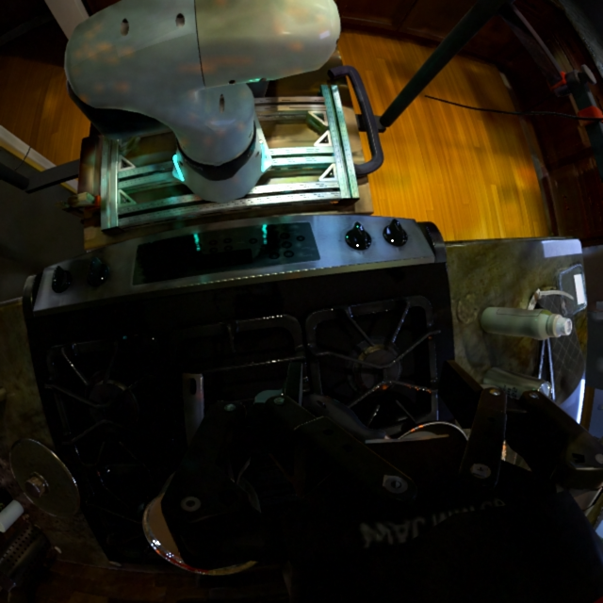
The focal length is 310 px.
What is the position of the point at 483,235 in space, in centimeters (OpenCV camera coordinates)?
(109.5, -39.9, 159.9)

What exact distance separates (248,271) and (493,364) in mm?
532

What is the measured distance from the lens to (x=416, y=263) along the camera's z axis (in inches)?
20.53

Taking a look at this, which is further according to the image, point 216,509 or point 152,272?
point 152,272

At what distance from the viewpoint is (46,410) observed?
41.0cm

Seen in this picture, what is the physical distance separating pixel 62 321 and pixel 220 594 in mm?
608

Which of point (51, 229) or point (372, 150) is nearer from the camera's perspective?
point (372, 150)

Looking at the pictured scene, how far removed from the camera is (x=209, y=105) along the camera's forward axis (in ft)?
0.915

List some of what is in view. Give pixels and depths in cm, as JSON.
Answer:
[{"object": "grate", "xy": [124, 343], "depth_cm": 40.8}, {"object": "stove knob", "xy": [59, 278], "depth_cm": 42.1}, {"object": "perforated metal kitchenware", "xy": [41, 533], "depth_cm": 38.7}, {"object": "glass lid", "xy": [53, 473], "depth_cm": 38.7}, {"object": "grey oven mitt", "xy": [568, 375], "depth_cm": 59.8}]

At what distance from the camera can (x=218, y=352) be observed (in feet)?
1.532

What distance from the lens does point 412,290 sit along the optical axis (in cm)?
52.1

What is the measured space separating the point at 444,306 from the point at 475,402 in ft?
1.500

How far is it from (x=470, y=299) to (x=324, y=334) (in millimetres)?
307

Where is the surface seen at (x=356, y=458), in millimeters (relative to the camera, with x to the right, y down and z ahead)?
(15, 42, 75)

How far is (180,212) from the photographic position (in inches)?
20.33

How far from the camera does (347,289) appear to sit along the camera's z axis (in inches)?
19.72

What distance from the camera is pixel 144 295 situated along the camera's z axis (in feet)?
1.457

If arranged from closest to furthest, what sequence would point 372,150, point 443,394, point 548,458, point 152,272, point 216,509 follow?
point 216,509 < point 548,458 < point 443,394 < point 152,272 < point 372,150
